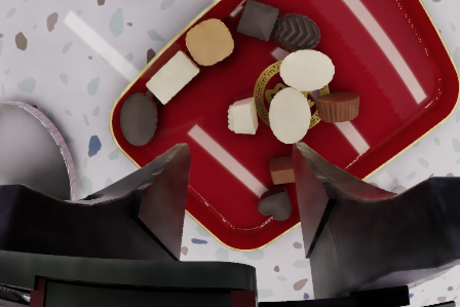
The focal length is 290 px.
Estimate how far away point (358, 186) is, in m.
0.085
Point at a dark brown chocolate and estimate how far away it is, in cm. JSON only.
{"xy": [296, 27], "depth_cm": 16.4}
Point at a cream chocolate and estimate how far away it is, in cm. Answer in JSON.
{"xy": [170, 83], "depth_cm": 18.6}
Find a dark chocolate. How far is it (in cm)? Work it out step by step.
Position in the image: (280, 203)
Opposite edges: (258, 210), (290, 200)
Apparent size = sqrt((290 - 258)**2 + (210 - 200)**2) = 34 px
True size ~ 2.7 cm
Depth = focal length * true size / apparent size = 290 * 2.7 / 34 = 23.0 cm
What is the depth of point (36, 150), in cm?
22.1
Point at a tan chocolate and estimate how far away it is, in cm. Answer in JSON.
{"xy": [215, 43], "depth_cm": 16.5}
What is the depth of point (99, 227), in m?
0.063
